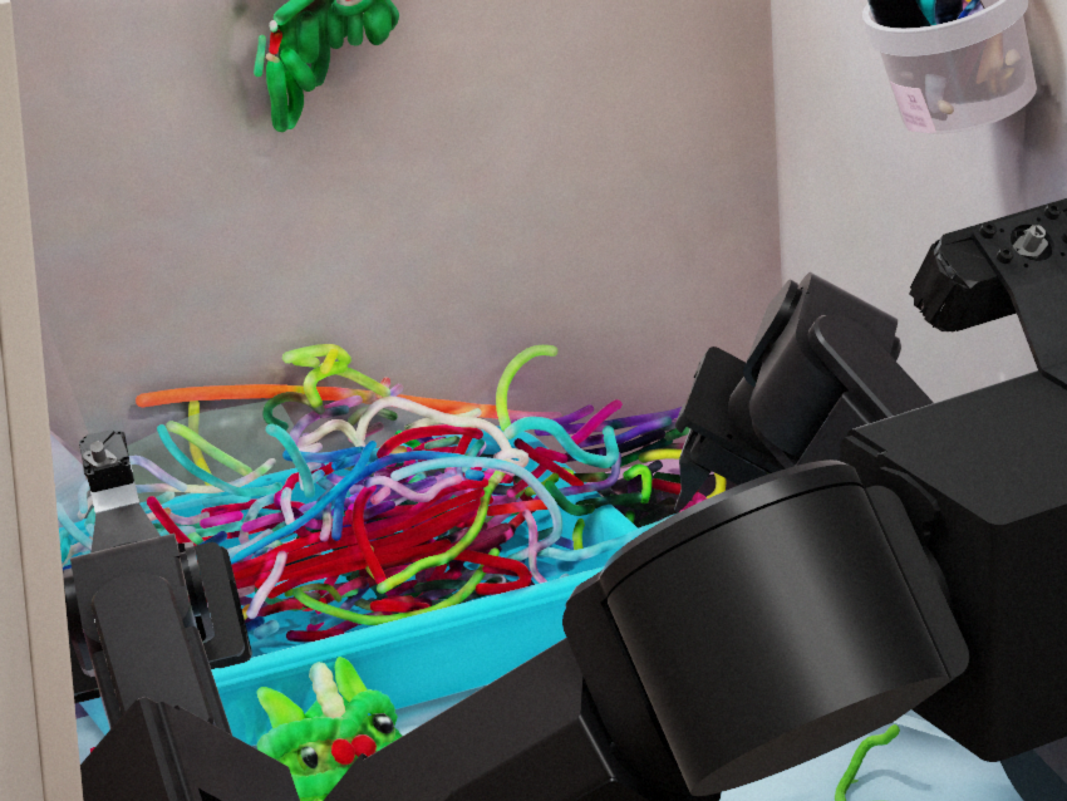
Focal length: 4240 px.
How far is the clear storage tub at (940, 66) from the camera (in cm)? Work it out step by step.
True size ≈ 8.7 cm
Edge pixels: (885, 68), (1032, 65)
Size in pixels = sqrt((1032 - 885)^2 + (68 - 65)^2) = 147 px
Distance = focal length * true size / size in pixels = 4240 * 8.7 / 147 = 250.9 cm
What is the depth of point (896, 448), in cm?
183.6
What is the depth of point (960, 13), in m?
2.46
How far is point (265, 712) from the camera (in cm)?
258.2
